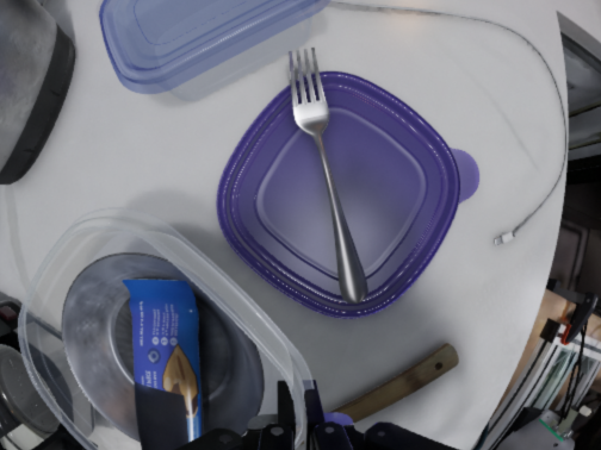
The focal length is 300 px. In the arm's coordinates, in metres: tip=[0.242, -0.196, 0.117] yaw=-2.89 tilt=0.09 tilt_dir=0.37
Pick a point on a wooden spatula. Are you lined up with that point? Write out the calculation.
Wooden spatula: pixel (420, 376)
Where the gripper would land: (299, 331)
Error right in the picture ≈ 0.101 m
Error up in the picture ≈ -0.044 m
Picture right, in the arm's axes = (cos(yaw), sin(yaw)) = (cos(-2.89), sin(-2.89)) = (-0.969, -0.249)
Picture up, in the arm's axes = (-sin(yaw), cos(yaw)) = (0.249, -0.969)
Move = error right · picture right + error up · picture up = 0.101 · (-0.969, -0.249) + (-0.044) · (0.249, -0.969) = (-0.109, 0.017) m
New position = tip + move = (0.242, -0.196) + (-0.109, 0.017) = (0.133, -0.179) m
Distance to move = √((-0.109)² + 0.017²) = 0.110 m
Lined up (within 0.02 m)? 0.110 ≥ 0.02, so no
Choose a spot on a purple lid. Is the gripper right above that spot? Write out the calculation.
Purple lid: pixel (413, 219)
Where the gripper would land: (299, 331)
Error right in the picture ≈ 0.084 m
Error up in the picture ≈ 0.088 m
Picture right, in the arm's axes = (cos(yaw), sin(yaw)) = (cos(-2.89), sin(-2.89)) = (-0.969, -0.249)
Picture up, in the arm's axes = (-sin(yaw), cos(yaw)) = (0.249, -0.969)
Move = error right · picture right + error up · picture up = 0.084 · (-0.969, -0.249) + 0.088 · (0.249, -0.969) = (-0.059, -0.106) m
New position = tip + move = (0.242, -0.196) + (-0.059, -0.106) = (0.183, -0.302) m
Distance to move = √((-0.059)² + (-0.106)²) = 0.121 m
Lined up (within 0.02 m)? 0.121 ≥ 0.02, so no
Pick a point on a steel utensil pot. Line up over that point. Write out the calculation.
Steel utensil pot: pixel (26, 69)
Where the gripper would land: (299, 331)
Error right in the picture ≈ -0.226 m
Error up in the picture ≈ 0.212 m
Picture right, in the arm's axes = (cos(yaw), sin(yaw)) = (cos(-2.89), sin(-2.89)) = (-0.969, -0.249)
Picture up, in the arm's axes = (-sin(yaw), cos(yaw)) = (0.249, -0.969)
Move = error right · picture right + error up · picture up = -0.226 · (-0.969, -0.249) + 0.212 · (0.249, -0.969) = (0.272, -0.149) m
New position = tip + move = (0.242, -0.196) + (0.272, -0.149) = (0.514, -0.345) m
Distance to move = √(0.272² + (-0.149)²) = 0.310 m
Already lined up (within 0.02 m)? 0.310 ≥ 0.02, so no
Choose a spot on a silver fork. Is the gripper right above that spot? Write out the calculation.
Silver fork: pixel (349, 267)
Where the gripper would land: (299, 331)
Error right in the picture ≈ 0.035 m
Error up in the picture ≈ 0.053 m
Picture right, in the arm's axes = (cos(yaw), sin(yaw)) = (cos(-2.89), sin(-2.89)) = (-0.969, -0.249)
Picture up, in the arm's axes = (-sin(yaw), cos(yaw)) = (0.249, -0.969)
Move = error right · picture right + error up · picture up = 0.035 · (-0.969, -0.249) + 0.053 · (0.249, -0.969) = (-0.021, -0.060) m
New position = tip + move = (0.242, -0.196) + (-0.021, -0.060) = (0.221, -0.256) m
Distance to move = √((-0.021)² + (-0.060)²) = 0.064 m
Lined up (within 0.02 m)? 0.064 ≥ 0.02, so no
